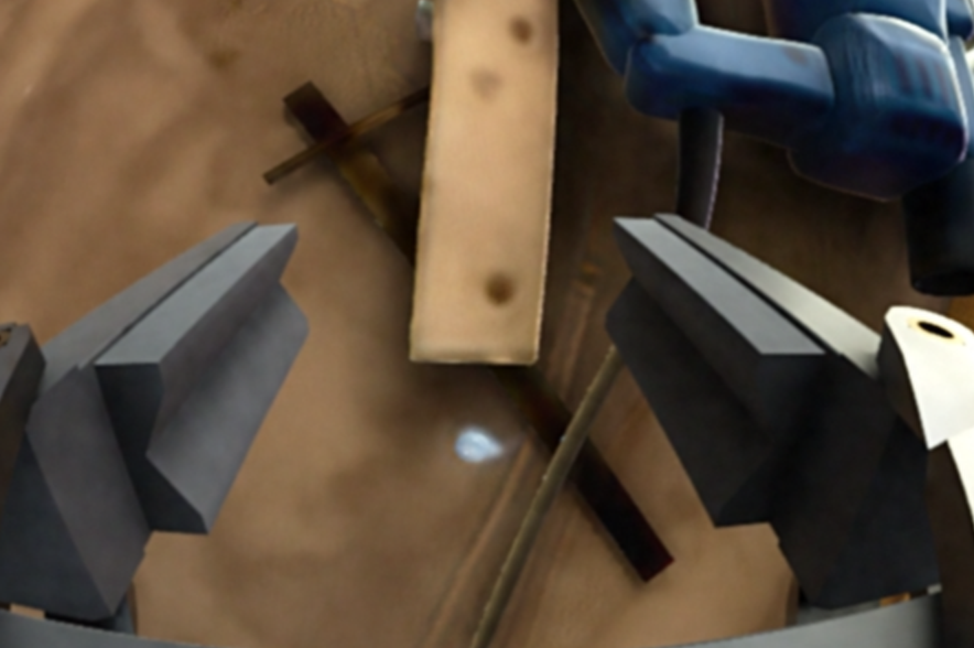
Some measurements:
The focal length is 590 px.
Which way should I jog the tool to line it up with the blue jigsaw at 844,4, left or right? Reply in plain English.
Going by the photo, right.
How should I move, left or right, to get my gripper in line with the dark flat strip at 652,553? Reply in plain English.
Right, I think.
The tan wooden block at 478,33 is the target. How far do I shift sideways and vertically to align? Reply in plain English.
Slide 0.007 metres to the right and 0.050 metres up.
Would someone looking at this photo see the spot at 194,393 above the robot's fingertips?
No.
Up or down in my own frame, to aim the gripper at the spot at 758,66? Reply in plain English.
For pointing at the spot at 758,66, the required vertical shift in the gripper frame is up.
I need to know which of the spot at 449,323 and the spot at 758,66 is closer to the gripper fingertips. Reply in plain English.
My pick is the spot at 449,323.
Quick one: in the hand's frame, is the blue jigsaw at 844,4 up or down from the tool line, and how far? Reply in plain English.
The gripper's vertical error to the blue jigsaw at 844,4, expressed in its own frame, is 0.073 metres up.
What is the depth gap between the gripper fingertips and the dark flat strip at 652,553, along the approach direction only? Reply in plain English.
0.018 metres.
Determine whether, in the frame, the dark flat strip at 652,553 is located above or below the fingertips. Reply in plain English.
In the frame, the dark flat strip at 652,553 is below the fingertips.
